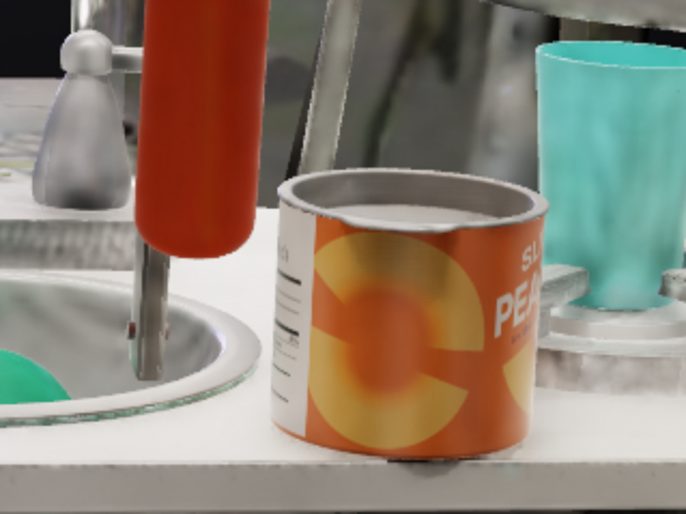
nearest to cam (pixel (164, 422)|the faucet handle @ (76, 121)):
Pixel (164, 422).
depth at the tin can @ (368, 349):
69.2 centimetres.
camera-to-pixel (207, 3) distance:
48.0 centimetres.
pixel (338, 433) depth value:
69.9 centimetres.
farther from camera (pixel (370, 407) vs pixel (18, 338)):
Pixel (18, 338).
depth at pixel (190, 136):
48.7 centimetres.
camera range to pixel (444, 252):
68.7 centimetres.
